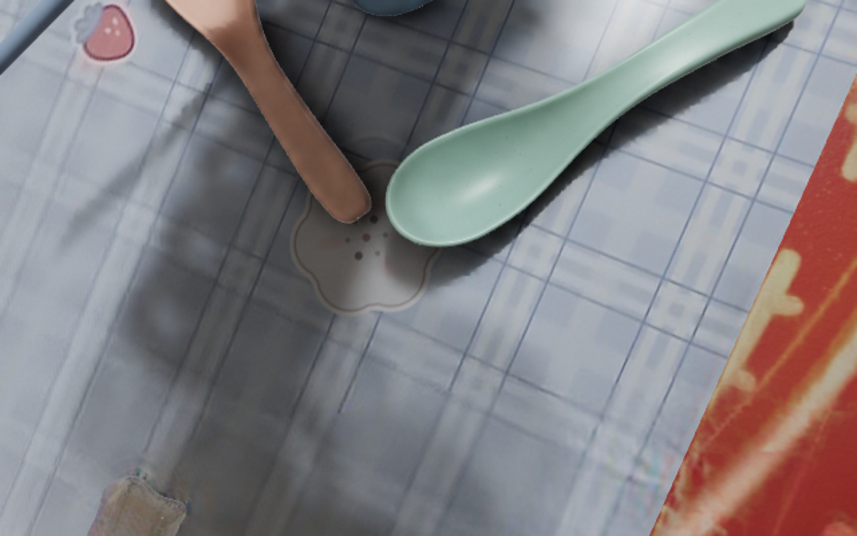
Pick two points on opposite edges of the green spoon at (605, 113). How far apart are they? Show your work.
Real size ≈ 14.6 cm
Endpoints: (389, 221), (796, 18)
Size in the image = √((796 - 389)² + (221 - 18)²) = 455 px
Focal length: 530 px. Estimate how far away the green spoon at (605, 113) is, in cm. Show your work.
Depth = focal length · real size / size in the image = 530 · 14.6 / 455 = 17.0 cm
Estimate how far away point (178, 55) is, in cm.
21.9
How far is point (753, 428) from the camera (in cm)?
17.4
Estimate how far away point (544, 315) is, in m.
0.19
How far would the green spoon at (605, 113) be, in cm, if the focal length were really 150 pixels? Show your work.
Depth = focal length · real size / size in the image = 150 · 14.6 / 455 = 4.8 cm
